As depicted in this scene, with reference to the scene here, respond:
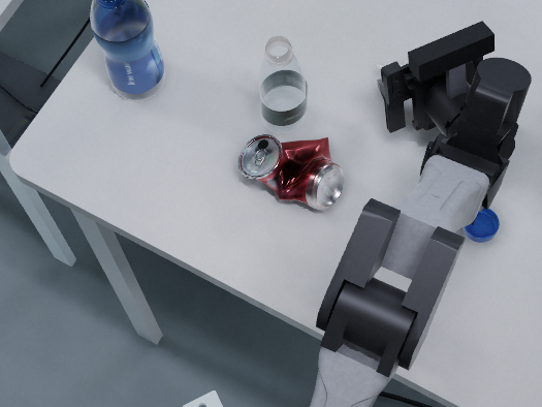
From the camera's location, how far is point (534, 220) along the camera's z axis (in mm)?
1368

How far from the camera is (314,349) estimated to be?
6.884ft

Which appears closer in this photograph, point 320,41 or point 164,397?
point 320,41

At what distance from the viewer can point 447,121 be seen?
50.60 inches

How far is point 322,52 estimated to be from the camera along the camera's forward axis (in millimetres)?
1481

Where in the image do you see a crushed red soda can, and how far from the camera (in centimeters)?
[304,167], 138.0 centimeters

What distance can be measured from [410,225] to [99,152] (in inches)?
21.13

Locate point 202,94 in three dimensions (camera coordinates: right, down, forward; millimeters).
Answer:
(-87, -139, 1466)

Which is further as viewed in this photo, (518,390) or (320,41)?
(320,41)

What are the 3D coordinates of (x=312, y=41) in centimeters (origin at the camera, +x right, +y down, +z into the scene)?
(5.3, -20.8, 148.8)

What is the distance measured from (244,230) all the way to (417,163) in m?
0.225

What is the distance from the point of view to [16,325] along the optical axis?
84.70 inches

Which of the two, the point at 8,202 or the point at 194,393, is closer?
the point at 194,393

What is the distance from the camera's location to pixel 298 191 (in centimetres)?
136.5

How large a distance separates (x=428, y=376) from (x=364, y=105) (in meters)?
0.350

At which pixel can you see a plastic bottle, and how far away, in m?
(126, 54), 1.355 m

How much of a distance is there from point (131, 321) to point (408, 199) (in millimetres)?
1083

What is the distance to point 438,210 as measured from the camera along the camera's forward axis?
106.2 centimetres

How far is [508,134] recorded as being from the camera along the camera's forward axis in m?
1.247
